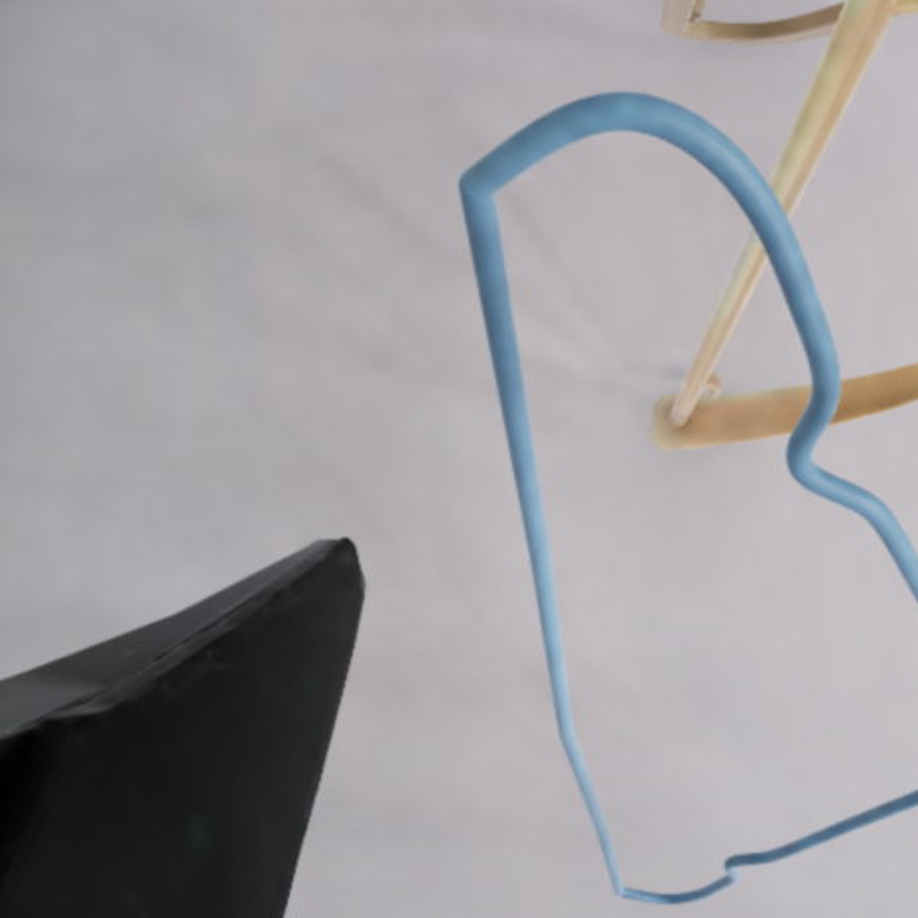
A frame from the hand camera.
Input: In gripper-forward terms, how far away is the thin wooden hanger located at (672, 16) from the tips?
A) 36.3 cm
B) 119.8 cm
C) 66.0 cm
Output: A
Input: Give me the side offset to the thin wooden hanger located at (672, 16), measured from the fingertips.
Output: Right 0.5 cm
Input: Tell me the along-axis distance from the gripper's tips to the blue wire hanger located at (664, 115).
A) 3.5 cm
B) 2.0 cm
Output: B
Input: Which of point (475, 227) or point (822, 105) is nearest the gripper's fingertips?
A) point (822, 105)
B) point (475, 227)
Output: B
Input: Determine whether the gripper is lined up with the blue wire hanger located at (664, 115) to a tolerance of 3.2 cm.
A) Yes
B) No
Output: B
